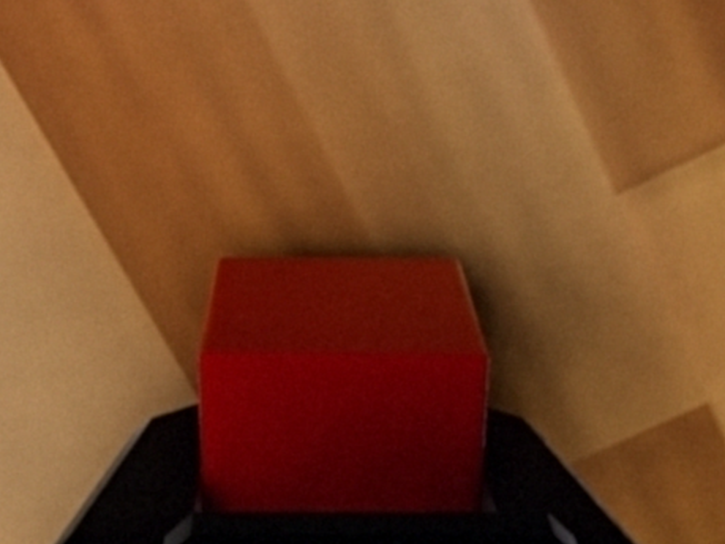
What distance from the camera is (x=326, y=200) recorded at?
166 millimetres

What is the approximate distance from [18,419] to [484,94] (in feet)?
0.25

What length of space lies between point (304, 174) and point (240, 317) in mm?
30

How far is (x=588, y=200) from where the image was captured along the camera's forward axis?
0.551ft

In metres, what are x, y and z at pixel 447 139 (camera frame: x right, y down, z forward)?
(0.011, -0.017, 0.164)

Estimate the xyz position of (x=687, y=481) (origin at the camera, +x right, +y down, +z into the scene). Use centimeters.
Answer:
(4.5, 2.9, 18.3)

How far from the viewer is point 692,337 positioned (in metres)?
0.17

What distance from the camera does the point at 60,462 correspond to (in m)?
0.18

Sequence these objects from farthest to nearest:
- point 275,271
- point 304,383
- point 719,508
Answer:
1. point 719,508
2. point 275,271
3. point 304,383

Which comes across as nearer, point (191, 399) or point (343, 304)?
point (343, 304)

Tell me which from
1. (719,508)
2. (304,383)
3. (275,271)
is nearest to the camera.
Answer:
(304,383)

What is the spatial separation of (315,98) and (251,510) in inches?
2.06

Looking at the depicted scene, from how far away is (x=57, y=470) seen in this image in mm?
177

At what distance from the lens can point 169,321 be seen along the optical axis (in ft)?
0.56

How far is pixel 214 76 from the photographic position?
160 millimetres

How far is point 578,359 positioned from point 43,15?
0.08 meters

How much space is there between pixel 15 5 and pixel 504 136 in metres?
0.06

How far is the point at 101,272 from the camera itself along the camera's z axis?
167 millimetres

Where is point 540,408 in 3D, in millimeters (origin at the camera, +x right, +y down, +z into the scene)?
(24, 18, 178)

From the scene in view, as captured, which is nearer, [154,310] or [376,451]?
[376,451]

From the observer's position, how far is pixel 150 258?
0.17 metres

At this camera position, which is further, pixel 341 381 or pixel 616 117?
pixel 616 117
